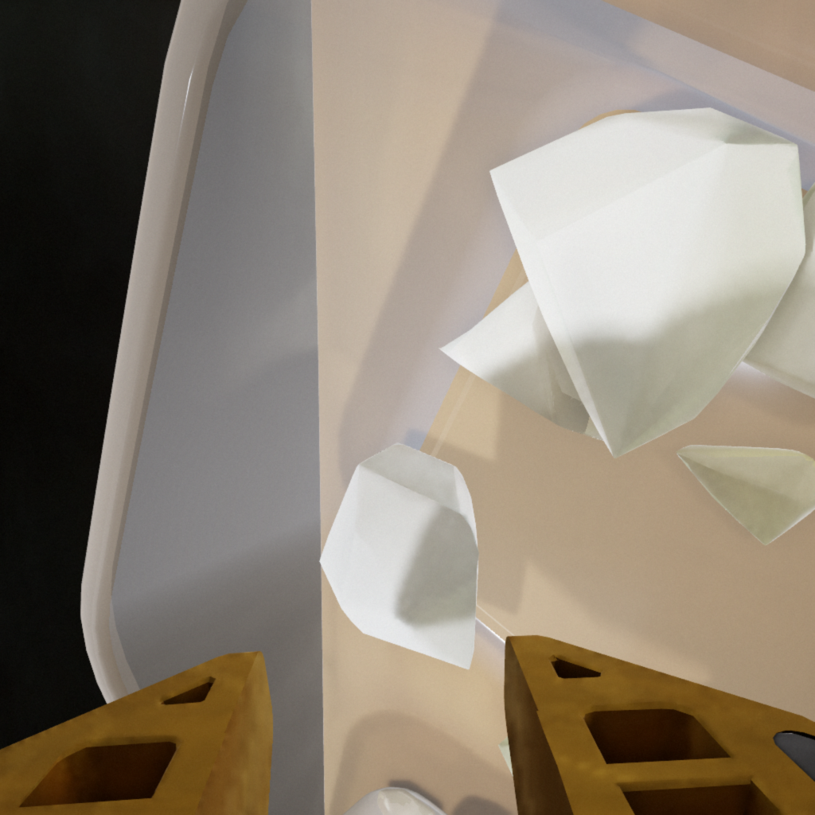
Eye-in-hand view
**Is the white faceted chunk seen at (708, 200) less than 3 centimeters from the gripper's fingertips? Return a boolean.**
False

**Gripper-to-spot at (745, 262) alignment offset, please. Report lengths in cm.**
Right: 4.2 centimeters, up: 5.0 centimeters.

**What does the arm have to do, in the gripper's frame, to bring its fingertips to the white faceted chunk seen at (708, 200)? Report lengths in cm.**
Right: 3.7 centimeters, up: 5.7 centimeters, forward: 1.1 centimeters.

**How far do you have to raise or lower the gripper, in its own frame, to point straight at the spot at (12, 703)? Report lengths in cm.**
Down: 3.1 centimeters.

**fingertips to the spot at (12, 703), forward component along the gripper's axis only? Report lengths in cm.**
Roughly 2.4 centimeters.

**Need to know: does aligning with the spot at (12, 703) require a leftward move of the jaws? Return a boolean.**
True

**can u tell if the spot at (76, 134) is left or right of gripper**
Left.

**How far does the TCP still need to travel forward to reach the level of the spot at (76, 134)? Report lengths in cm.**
Roughly 5.0 centimeters.

